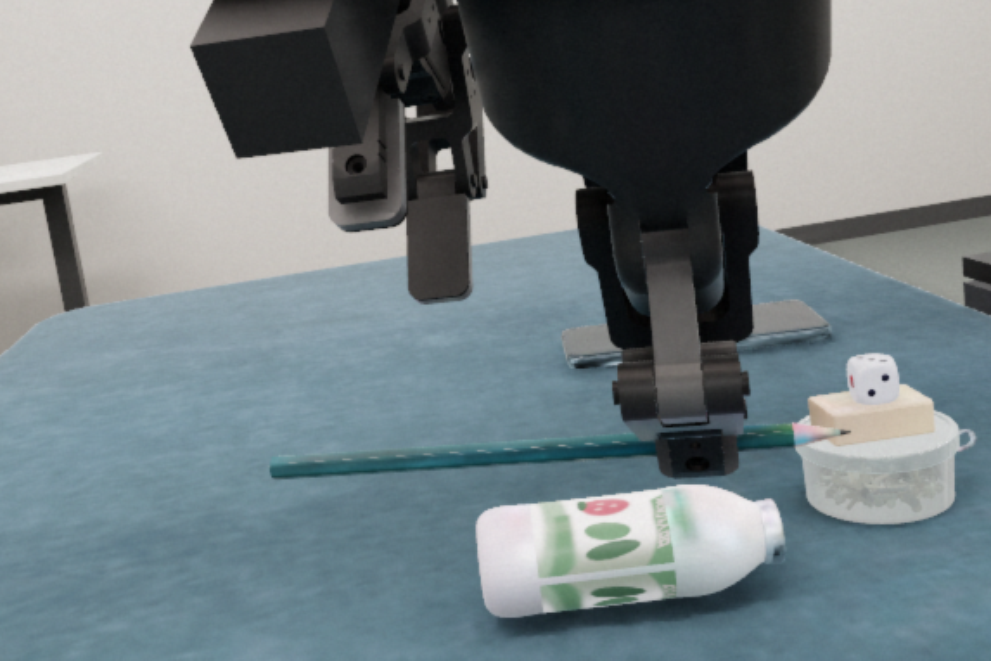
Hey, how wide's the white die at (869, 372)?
20 mm

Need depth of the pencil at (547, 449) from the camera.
335 mm

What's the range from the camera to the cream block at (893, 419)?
464 mm

